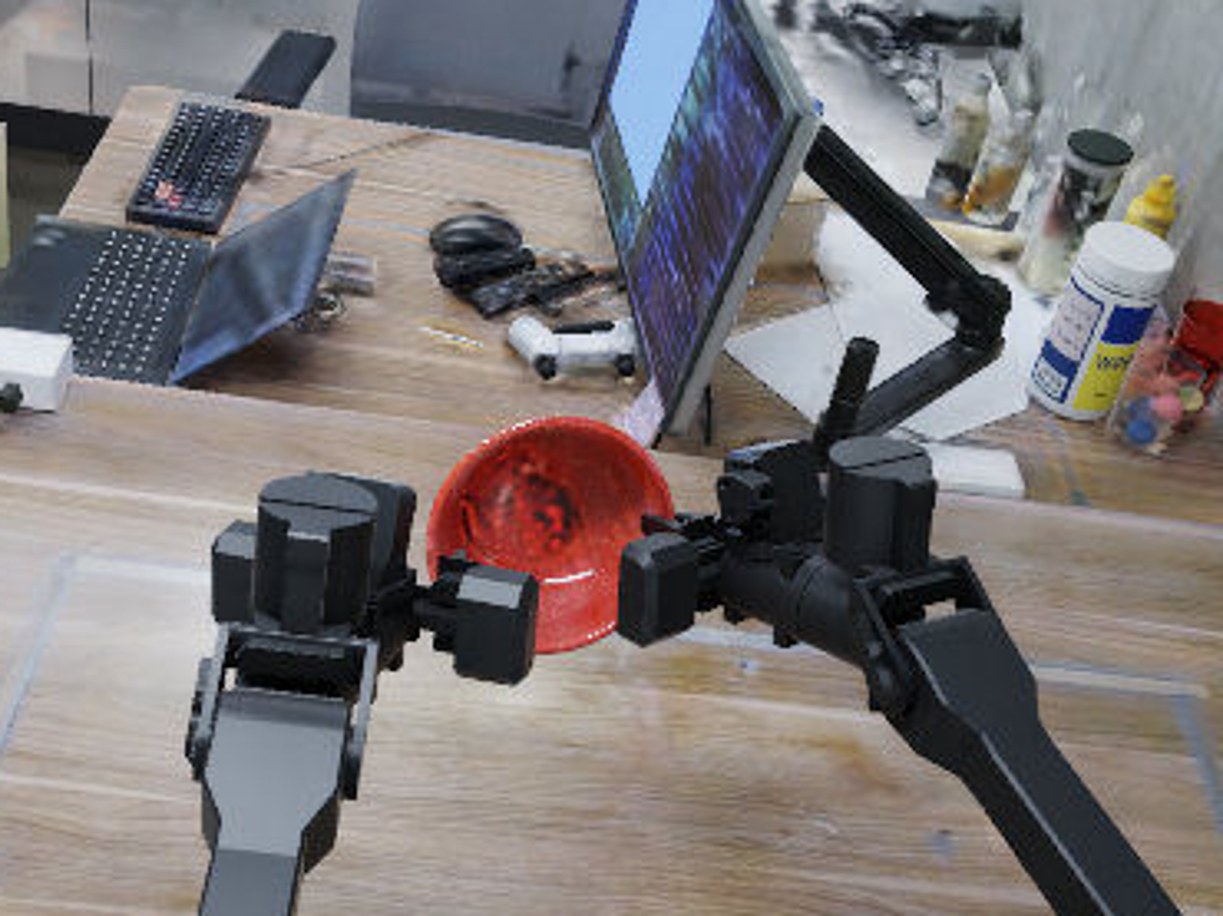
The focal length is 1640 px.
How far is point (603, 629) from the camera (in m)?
1.073
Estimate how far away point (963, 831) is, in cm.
137.2
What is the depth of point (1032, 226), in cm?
228.1
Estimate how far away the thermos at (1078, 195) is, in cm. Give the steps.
Real size ≈ 22.5 cm
Opposite edges: (1037, 293), (1106, 132)
Size in pixels = √((1106 - 1037)² + (293 - 132)²) = 175 px
Distance from the camera = focal length × real size / size in pixels = 1640 × 22.5 / 175 = 210.9 cm
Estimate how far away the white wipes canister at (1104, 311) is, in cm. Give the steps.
Real size ≈ 23.8 cm
Opposite edges: (1061, 415), (1139, 228)
Size in pixels = √((1139 - 1061)² + (415 - 228)²) = 203 px
Distance from the camera = focal length × real size / size in pixels = 1640 × 23.8 / 203 = 192.3 cm
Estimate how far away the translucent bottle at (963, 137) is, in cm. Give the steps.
Real size ≈ 19.7 cm
Opposite edges: (940, 207), (984, 75)
Size in pixels = √((984 - 940)² + (207 - 75)²) = 139 px
Distance from the camera = focal length × real size / size in pixels = 1640 × 19.7 / 139 = 232.4 cm
